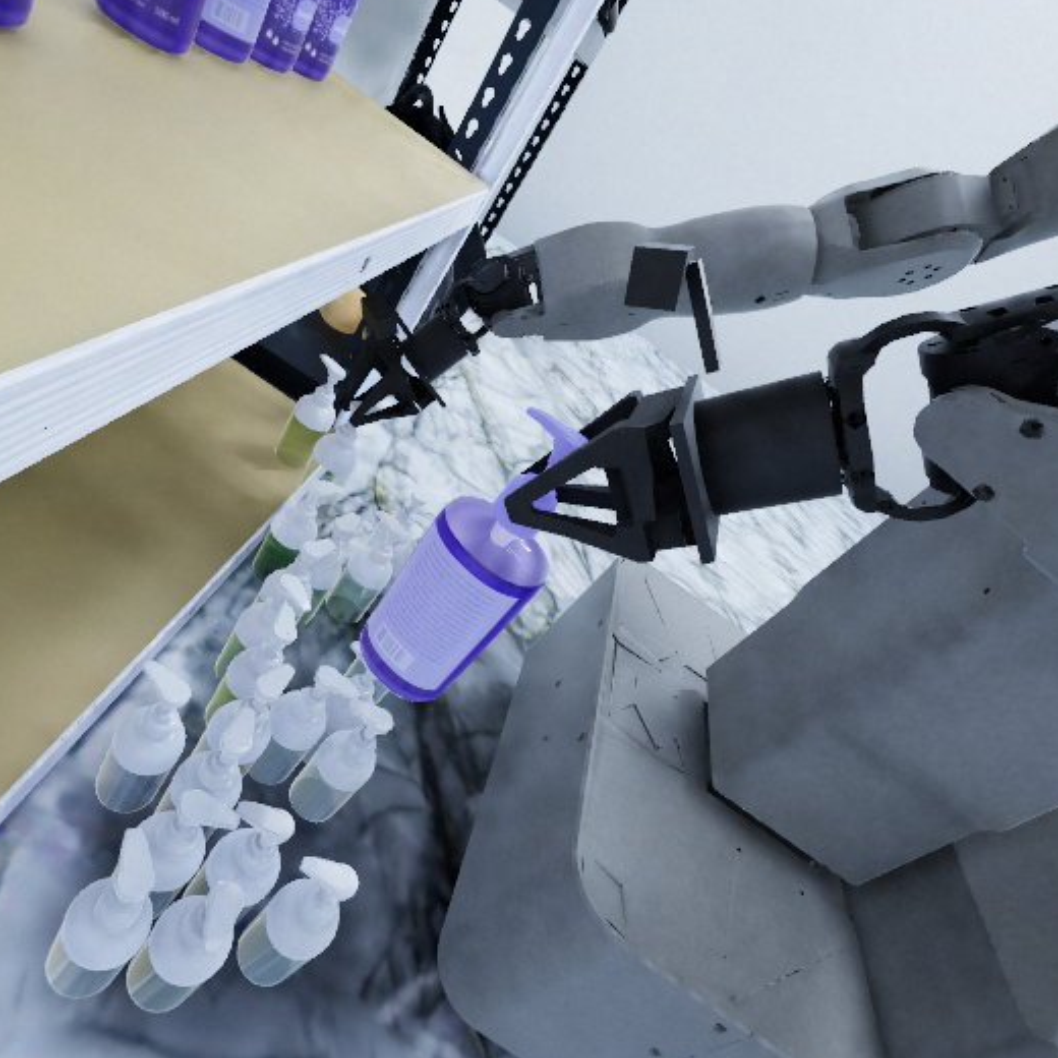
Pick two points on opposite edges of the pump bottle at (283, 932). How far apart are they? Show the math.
Actual size ~ 5.1 cm
Edges: (262, 911), (311, 960)
Size in the image = sqrt((311 - 262)**2 + (960 - 911)**2) = 69 px
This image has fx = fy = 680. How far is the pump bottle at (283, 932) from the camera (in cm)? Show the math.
Depth = focal length * actual size / size in the image = 680 * 5.1 / 69 = 50.3 cm
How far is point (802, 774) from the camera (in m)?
0.54
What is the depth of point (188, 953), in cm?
45.4
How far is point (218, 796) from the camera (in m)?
0.54
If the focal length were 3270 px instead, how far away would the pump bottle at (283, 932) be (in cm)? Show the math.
Depth = focal length * actual size / size in the image = 3270 * 5.1 / 69 = 241.7 cm
